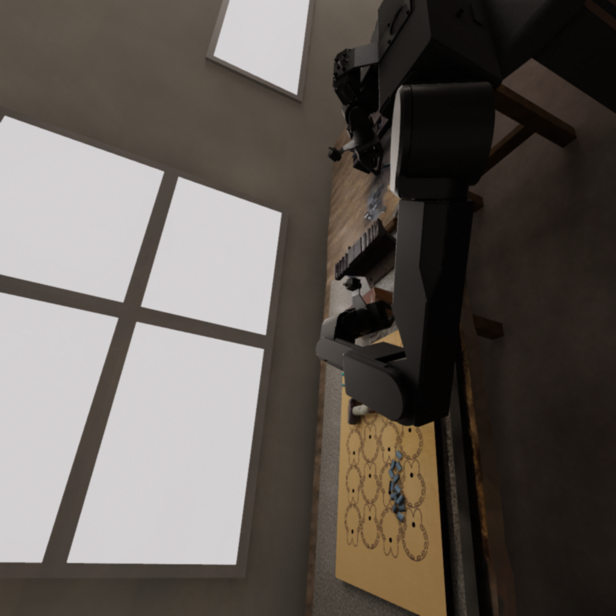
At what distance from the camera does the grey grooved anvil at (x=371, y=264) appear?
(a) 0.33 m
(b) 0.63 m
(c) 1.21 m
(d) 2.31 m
c
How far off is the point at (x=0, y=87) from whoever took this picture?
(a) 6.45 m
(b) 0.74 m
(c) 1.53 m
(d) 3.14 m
c
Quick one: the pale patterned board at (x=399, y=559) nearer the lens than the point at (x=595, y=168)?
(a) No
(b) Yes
b
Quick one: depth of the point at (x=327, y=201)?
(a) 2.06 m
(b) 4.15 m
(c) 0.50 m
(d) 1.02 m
a
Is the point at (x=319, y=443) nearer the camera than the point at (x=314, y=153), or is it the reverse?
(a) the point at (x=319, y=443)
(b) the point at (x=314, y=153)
a
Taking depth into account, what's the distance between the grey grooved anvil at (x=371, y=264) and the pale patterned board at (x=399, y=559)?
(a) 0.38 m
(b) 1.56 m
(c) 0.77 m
c
